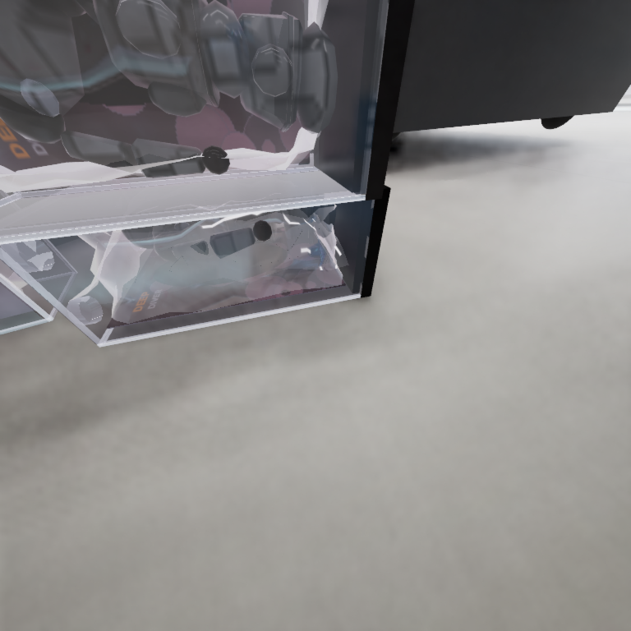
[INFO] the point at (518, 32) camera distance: 0.236 metres
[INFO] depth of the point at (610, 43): 0.297 metres
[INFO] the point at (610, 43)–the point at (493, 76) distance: 0.217 metres
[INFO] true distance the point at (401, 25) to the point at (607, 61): 0.567 metres
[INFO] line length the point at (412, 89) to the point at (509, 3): 0.119 metres
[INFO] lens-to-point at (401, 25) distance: 0.043 metres
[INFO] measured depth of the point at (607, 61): 0.313 metres
